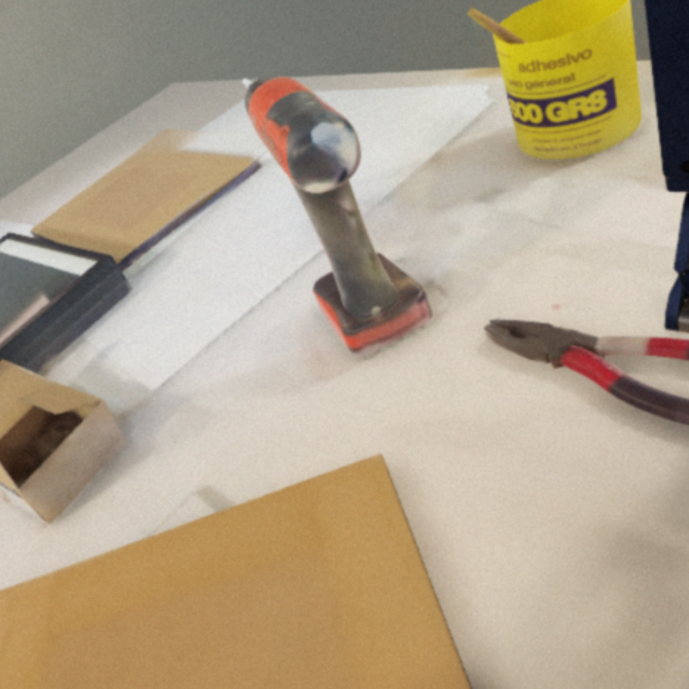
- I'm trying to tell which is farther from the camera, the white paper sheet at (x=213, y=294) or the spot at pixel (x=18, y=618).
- the white paper sheet at (x=213, y=294)
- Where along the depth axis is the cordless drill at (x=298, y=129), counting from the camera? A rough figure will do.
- 16 inches
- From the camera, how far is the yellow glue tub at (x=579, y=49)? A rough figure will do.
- 22 inches
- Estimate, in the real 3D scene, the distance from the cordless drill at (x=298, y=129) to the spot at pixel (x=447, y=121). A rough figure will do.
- 15 inches
